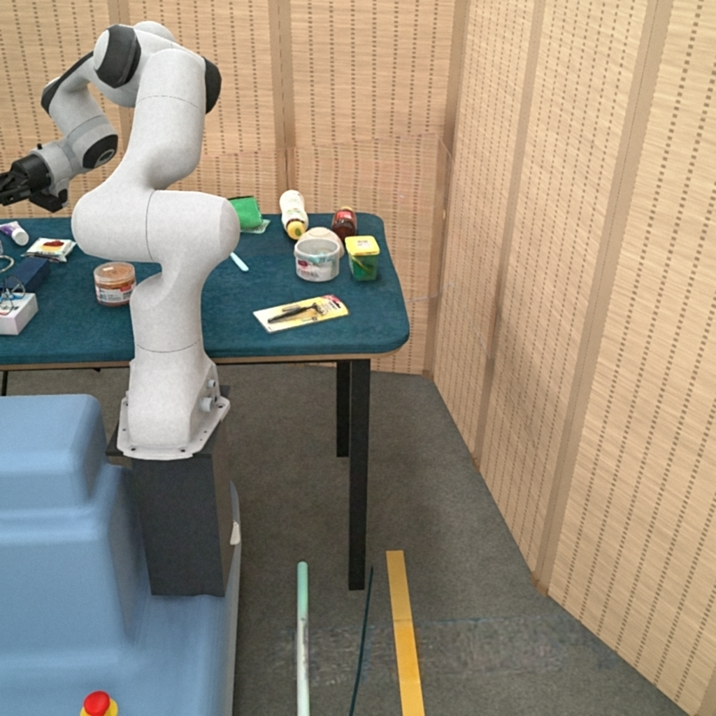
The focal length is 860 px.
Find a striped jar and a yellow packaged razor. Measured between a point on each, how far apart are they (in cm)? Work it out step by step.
Striped jar: pixel (107, 296), depth ≈ 181.2 cm
Yellow packaged razor: pixel (333, 309), depth ≈ 181.7 cm
Difference across the image ≈ 47.5 cm
Depth difference = 181.7 - 181.2 = 0.5 cm
Distance = √(difference across the image² + depth difference²) = √(47.5² + 0.5²) = 47.5 cm
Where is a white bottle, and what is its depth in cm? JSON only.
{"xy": [292, 203], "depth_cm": 220.2}
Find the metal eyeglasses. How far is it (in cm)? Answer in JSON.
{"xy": [17, 290], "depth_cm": 175.6}
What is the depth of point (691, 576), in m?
1.731
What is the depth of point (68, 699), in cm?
146.9
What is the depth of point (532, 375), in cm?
209.9
